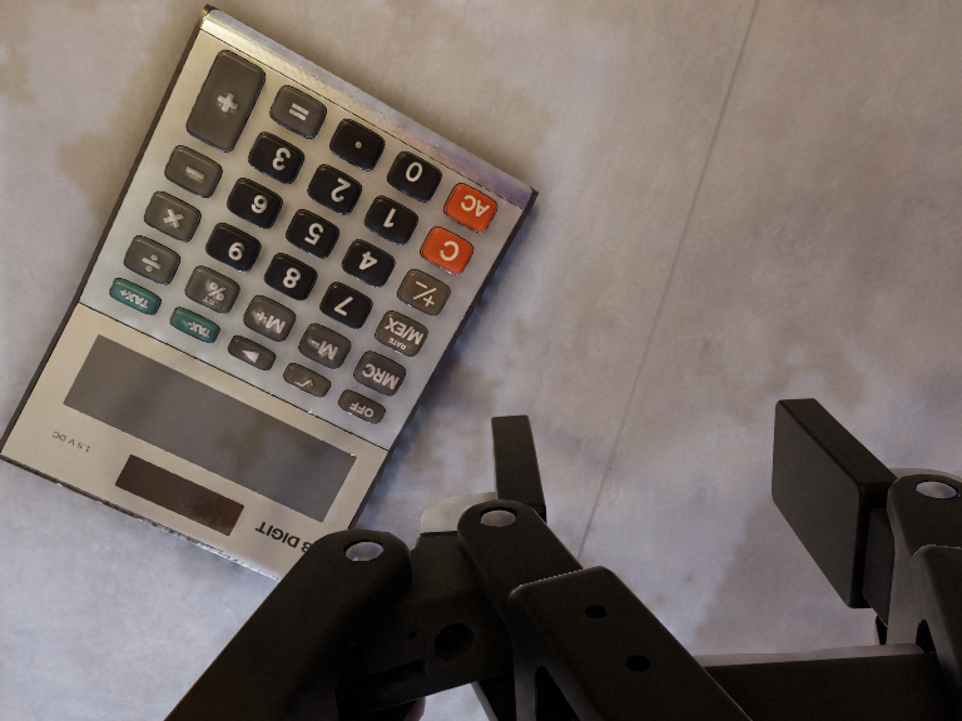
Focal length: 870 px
Prompt: aligned with pixel (398, 363) within 2.3 cm?
Response: no

Prompt: How should I move, left or right, to get my gripper in line with the grey calculator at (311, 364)?
Response: left

Prompt: alignment move for pixel (544, 449) in centimeters?
Response: 1.0 cm left, then 5.0 cm down

Prompt: i need the depth for the grey calculator
(in centimeters)
Response: 25.4 cm

